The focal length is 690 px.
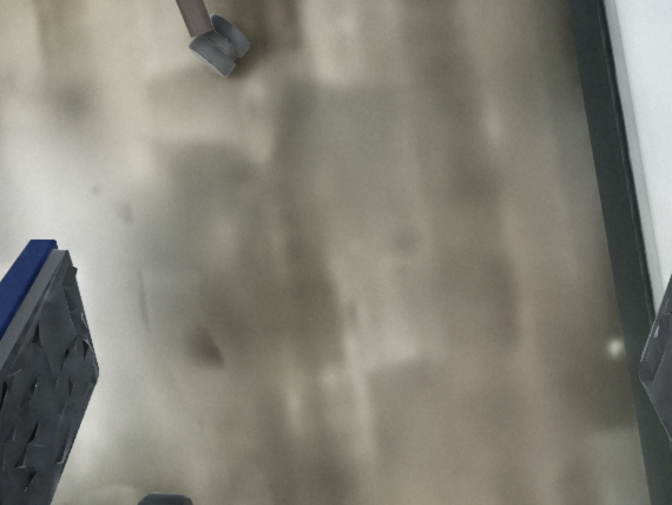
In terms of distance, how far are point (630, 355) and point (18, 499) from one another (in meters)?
0.81

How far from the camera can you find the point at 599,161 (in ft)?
2.60

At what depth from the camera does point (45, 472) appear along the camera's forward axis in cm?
9.1

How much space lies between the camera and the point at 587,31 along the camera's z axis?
767mm

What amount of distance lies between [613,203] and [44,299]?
768mm

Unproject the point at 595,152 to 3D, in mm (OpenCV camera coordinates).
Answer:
(298, -114, 799)

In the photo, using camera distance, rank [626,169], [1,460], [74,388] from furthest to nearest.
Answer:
1. [626,169]
2. [74,388]
3. [1,460]

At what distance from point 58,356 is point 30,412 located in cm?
1.0

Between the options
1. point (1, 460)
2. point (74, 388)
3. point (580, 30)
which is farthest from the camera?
point (580, 30)

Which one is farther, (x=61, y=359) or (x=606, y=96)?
(x=606, y=96)

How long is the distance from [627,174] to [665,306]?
0.69m

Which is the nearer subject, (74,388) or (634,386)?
(74,388)

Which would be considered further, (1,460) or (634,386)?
(634,386)

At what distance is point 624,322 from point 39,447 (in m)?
0.80

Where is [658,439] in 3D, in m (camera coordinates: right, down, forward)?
(0.349, 0.202, 0.759)

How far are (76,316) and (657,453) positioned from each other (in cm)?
80.0

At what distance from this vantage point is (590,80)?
78.2cm

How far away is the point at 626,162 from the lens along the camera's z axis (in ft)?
2.41

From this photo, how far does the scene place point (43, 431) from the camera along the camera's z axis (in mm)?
91

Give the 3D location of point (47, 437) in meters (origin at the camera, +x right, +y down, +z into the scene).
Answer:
(-0.038, 0.024, 0.092)

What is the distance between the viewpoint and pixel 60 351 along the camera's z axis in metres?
0.10

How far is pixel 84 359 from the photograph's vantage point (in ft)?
0.35

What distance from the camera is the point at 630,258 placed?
755 millimetres
